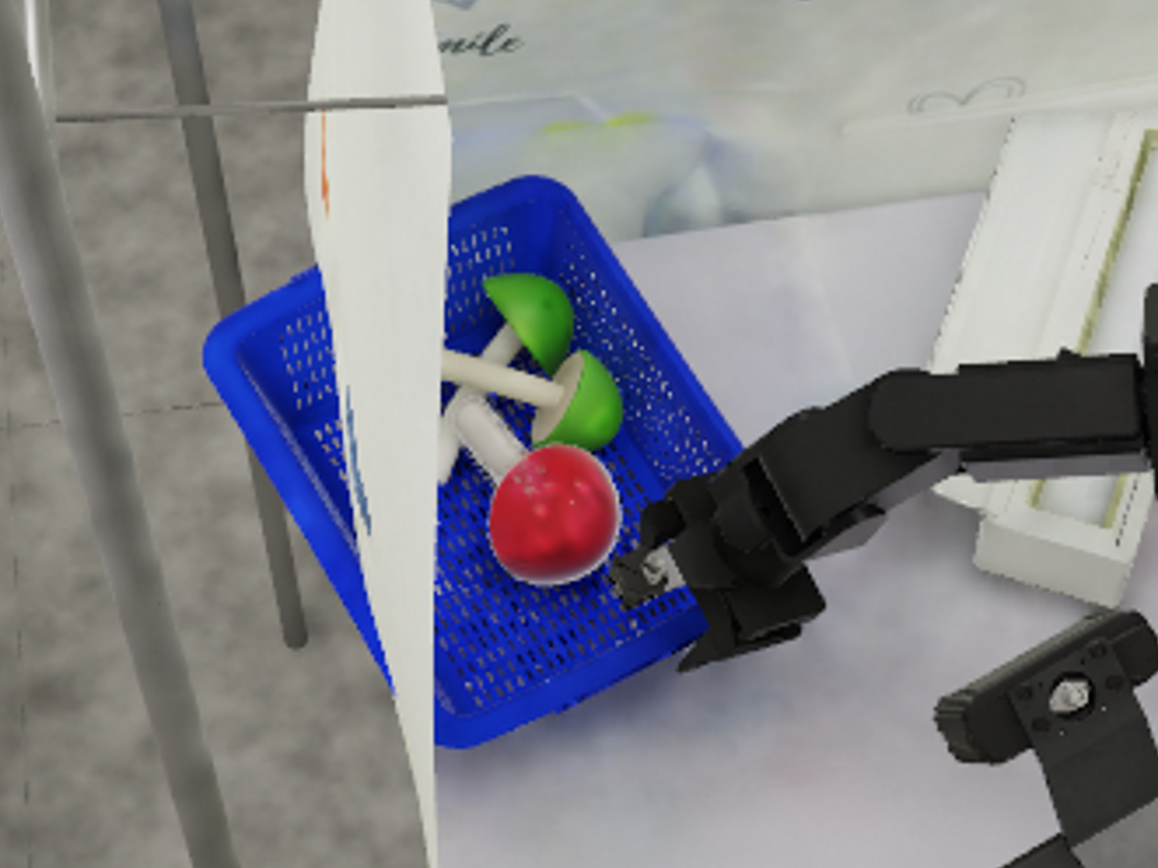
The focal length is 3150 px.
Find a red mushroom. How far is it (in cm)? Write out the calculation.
Pixel: (575, 495)
Edge pixels: (489, 498), (597, 460)
Size in the image = √((597 − 489)² + (498 − 460)²) = 114 px
Actual size ≈ 7.3 cm
Depth = focal length × actual size / size in the image = 3150 × 7.3 / 114 = 201.7 cm
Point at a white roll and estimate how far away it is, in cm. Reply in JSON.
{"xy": [1138, 257], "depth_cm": 208.1}
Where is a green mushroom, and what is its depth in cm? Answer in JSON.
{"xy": [592, 393], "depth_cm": 202.7}
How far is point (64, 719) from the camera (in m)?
2.82
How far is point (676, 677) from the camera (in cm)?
200.4
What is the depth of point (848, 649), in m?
2.01
